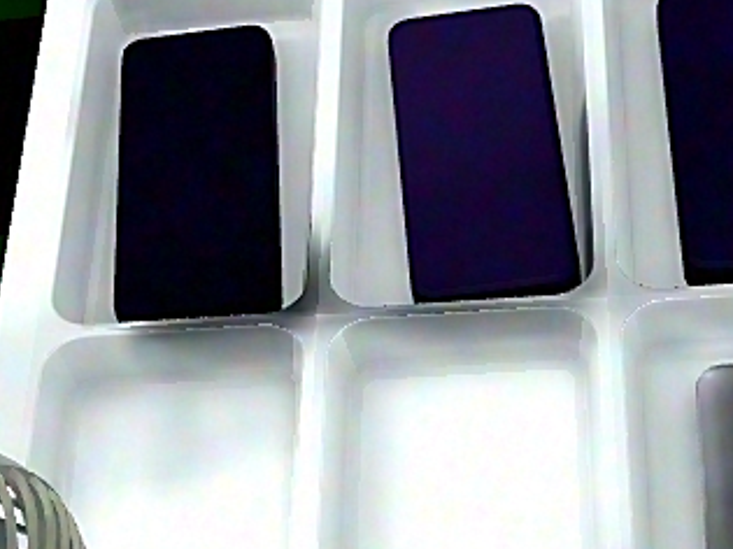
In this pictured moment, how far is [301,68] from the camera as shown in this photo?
0.796 m

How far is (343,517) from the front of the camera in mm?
665

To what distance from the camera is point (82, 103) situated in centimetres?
77.1

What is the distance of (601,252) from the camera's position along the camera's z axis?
69.5 cm

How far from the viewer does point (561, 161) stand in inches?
28.86

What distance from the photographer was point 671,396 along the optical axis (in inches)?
26.84

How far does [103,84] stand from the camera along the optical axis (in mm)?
793
